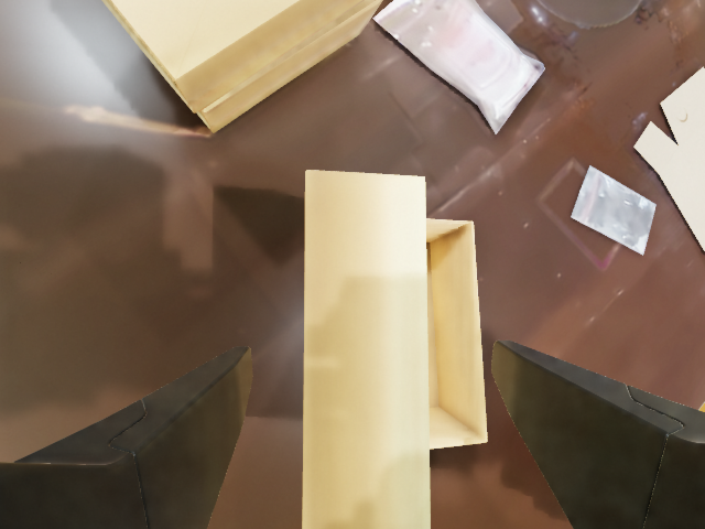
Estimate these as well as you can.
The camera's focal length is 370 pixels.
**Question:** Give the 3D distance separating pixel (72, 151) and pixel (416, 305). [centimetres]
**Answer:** around 21.9 centimeters

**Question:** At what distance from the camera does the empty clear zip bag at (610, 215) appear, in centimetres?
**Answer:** around 30.6 centimeters

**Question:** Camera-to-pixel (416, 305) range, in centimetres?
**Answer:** around 11.7 centimeters

